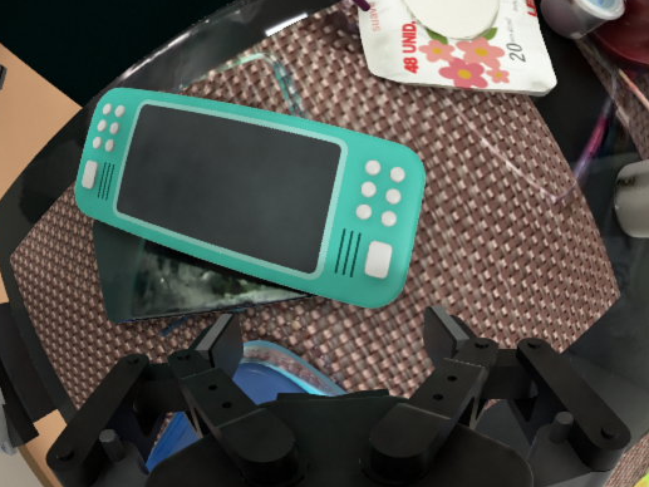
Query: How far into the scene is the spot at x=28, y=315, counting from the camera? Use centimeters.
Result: It's about 21.5 centimeters away.
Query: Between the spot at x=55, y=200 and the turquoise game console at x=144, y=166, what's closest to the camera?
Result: Pretty sure it's the turquoise game console at x=144, y=166.
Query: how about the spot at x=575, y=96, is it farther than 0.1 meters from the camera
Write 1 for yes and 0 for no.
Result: 1
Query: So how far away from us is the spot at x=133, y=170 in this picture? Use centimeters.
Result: 17.0 centimeters, roughly.
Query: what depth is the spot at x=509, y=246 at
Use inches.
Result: Roughly 7.3 inches from the viewpoint.
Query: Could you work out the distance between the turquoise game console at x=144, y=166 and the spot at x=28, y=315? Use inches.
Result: ~8.5 inches
